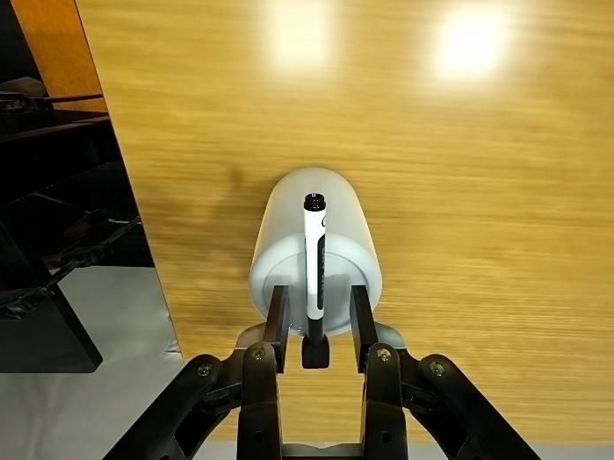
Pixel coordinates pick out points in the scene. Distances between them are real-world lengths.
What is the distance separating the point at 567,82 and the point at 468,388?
0.258m

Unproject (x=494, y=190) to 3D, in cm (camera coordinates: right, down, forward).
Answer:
(18.1, -3.8, 24.9)

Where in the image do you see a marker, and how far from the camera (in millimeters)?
(314, 275), 138 millimeters

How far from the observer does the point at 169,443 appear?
84mm

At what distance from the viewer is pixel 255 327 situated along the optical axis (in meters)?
0.122

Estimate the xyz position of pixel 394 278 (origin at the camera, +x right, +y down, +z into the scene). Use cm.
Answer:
(10.3, 5.7, 30.4)

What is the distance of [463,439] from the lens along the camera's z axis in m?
0.092

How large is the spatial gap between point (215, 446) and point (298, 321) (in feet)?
2.135

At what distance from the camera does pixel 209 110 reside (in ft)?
0.731

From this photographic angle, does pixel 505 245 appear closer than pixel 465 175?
No

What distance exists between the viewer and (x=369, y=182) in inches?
9.79

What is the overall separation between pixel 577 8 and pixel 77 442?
1.051 m

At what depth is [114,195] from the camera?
1.126m

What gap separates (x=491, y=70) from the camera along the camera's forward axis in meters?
0.202

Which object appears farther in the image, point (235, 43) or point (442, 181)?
point (442, 181)

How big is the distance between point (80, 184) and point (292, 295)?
4.336ft

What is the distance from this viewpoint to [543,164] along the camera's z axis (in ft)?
0.774

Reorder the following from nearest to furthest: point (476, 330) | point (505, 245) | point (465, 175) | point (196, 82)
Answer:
point (196, 82)
point (465, 175)
point (505, 245)
point (476, 330)
